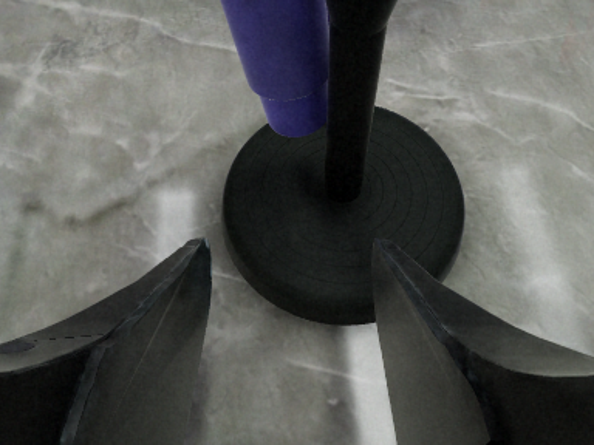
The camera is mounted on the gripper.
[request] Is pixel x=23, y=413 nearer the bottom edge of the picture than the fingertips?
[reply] yes
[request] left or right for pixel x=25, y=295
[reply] left
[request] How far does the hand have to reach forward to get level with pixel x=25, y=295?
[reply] 1.5 cm
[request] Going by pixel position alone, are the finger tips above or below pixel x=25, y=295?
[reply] above
